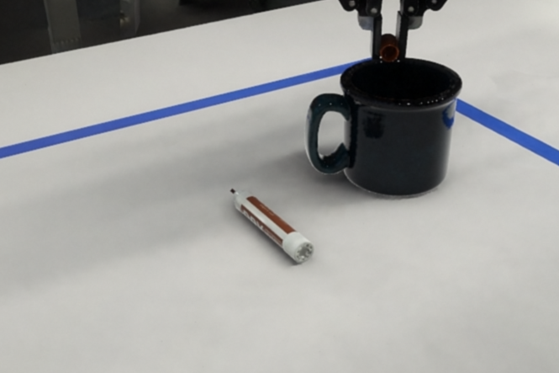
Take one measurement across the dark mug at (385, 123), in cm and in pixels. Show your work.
Real size ≈ 12.5 cm
Opposite edges: (307, 110), (452, 135)
Apparent size = sqrt((452 - 307)^2 + (135 - 110)^2) = 147 px
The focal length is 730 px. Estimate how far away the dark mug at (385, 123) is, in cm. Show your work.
Depth = focal length * real size / apparent size = 730 * 12.5 / 147 = 62.1 cm
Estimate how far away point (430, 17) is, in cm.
105.4
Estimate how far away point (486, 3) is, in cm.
110.1
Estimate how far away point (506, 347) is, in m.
0.48
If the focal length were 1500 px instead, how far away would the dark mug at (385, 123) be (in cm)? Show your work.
Depth = focal length * real size / apparent size = 1500 * 12.5 / 147 = 127.6 cm
